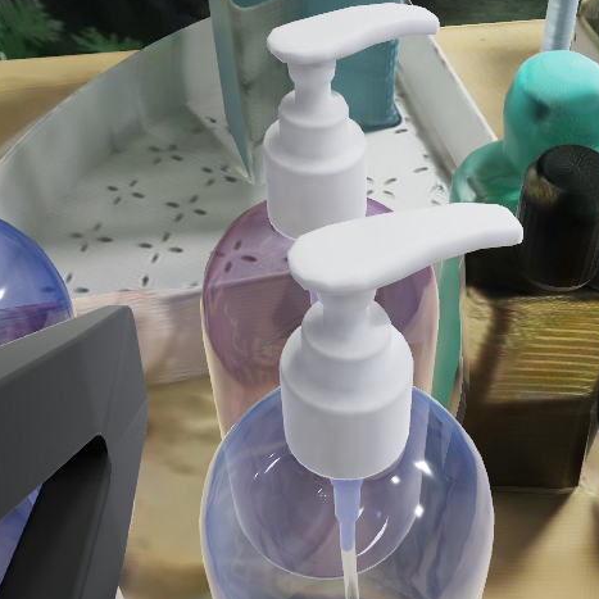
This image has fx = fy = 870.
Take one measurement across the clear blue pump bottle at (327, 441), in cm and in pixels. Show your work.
Actual size ≈ 6.0 cm
Edge pixels: (227, 432), (480, 457)
Apparent size = √((480 − 227)² + (457 − 432)²) = 254 px
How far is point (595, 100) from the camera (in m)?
0.27
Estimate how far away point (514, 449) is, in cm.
33.1
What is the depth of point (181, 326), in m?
0.37
